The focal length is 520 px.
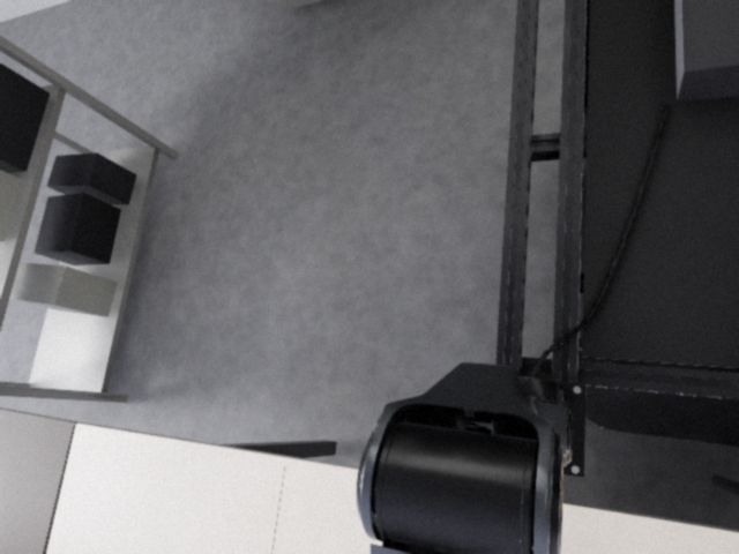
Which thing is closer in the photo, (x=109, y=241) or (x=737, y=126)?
(x=737, y=126)

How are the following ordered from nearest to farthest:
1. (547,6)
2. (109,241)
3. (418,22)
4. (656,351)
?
(656,351)
(547,6)
(418,22)
(109,241)

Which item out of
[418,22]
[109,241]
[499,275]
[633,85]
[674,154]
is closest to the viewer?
[674,154]

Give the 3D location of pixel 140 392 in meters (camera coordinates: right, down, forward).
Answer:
(-0.852, 0.432, 1.926)

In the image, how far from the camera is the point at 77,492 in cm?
94.9

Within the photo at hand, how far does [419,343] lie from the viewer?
5.099ft

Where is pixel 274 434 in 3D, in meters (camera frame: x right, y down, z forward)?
(-0.306, 0.507, 1.664)

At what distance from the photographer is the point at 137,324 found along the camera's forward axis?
79.50 inches

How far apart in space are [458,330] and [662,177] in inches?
34.61

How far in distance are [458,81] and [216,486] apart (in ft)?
4.762

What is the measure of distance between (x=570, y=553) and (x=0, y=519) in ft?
3.421

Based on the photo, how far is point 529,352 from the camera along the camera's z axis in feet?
4.675

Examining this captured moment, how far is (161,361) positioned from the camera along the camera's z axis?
192.6 centimetres

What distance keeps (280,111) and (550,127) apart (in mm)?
1023

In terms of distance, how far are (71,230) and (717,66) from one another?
77.41 inches

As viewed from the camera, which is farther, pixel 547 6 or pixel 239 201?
pixel 239 201

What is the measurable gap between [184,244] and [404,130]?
96.3 cm

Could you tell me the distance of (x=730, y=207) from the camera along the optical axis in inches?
25.90

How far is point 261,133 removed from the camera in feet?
6.657

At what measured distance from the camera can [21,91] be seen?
5.367 feet

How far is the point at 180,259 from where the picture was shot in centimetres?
202.2

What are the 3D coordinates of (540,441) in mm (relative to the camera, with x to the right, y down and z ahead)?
(82, 78, 247)

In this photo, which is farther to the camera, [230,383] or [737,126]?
[230,383]
